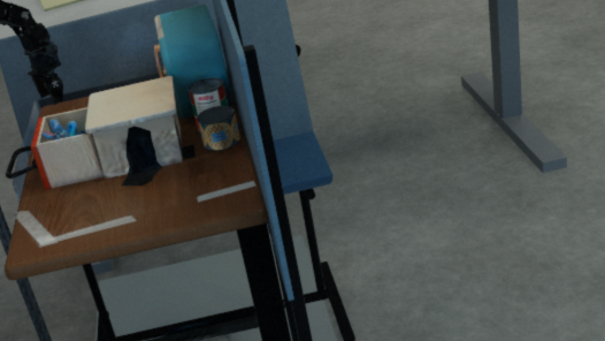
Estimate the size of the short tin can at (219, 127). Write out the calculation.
Physical size ≈ 6.1 cm
Endpoints: (201, 132), (236, 124)
Apparent size = √((236 − 201)² + (132 − 124)²) = 36 px
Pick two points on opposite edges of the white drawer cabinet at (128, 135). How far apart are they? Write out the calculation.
Physical size ≈ 15.1 cm
Endpoints: (95, 146), (178, 120)
Apparent size = √((178 − 95)² + (146 − 120)²) = 87 px
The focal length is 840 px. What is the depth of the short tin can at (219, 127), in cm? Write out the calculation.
Distance = focal length × physical size / apparent size = 840 × 6.1 / 36 = 142.3 cm
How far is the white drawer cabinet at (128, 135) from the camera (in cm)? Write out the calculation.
Distance = focal length × physical size / apparent size = 840 × 15.1 / 87 = 145.8 cm
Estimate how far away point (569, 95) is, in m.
2.716
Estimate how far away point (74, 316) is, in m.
2.214
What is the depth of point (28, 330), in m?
2.202
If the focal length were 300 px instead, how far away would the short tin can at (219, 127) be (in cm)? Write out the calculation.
Distance = focal length × physical size / apparent size = 300 × 6.1 / 36 = 50.8 cm
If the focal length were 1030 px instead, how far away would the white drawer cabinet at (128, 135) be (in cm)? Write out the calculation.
Distance = focal length × physical size / apparent size = 1030 × 15.1 / 87 = 178.8 cm
